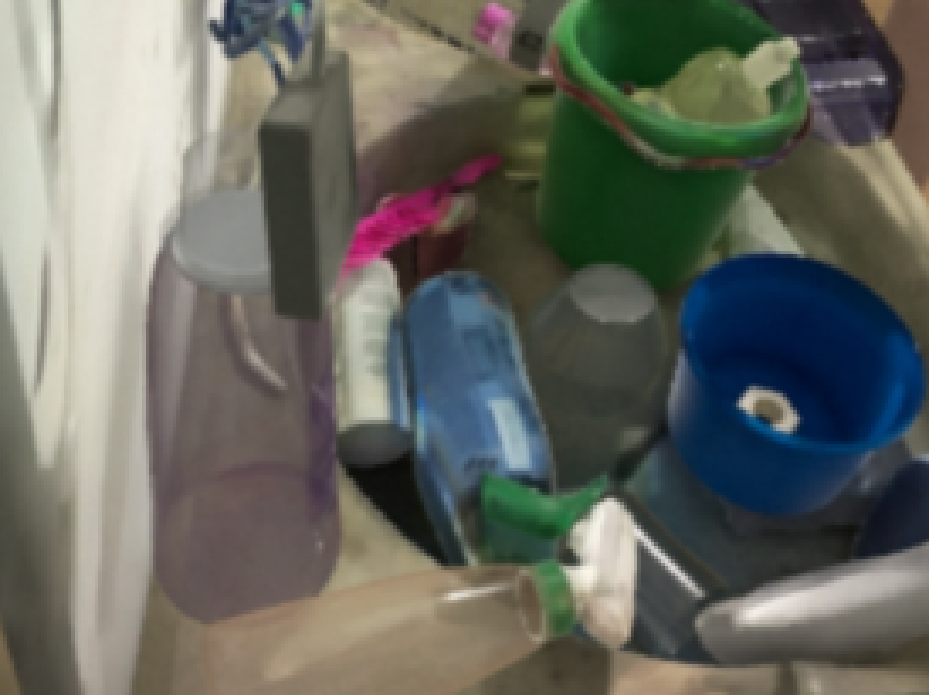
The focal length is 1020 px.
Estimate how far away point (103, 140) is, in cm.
30.6
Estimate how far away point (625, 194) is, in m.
0.760
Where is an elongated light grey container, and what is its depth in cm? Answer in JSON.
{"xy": [781, 615], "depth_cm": 57.3}
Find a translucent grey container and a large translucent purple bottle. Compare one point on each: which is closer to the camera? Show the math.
Translucent grey container: pixel (564, 350), depth ≈ 69.5 cm
Large translucent purple bottle: pixel (245, 510), depth ≈ 44.3 cm
Comparison: 44.3 < 69.5
Closer: large translucent purple bottle
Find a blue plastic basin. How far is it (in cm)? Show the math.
Position in the image: (818, 344)
Edges: (690, 467), (869, 288)
Size in pixels = sqrt((869 - 690)^2 + (467 - 288)^2) = 253 px
Physical size ≈ 17.5 cm
Depth = focal length * physical size / size in pixels = 1020 * 17.5 / 253 = 70.6 cm
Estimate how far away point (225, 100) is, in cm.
78.2
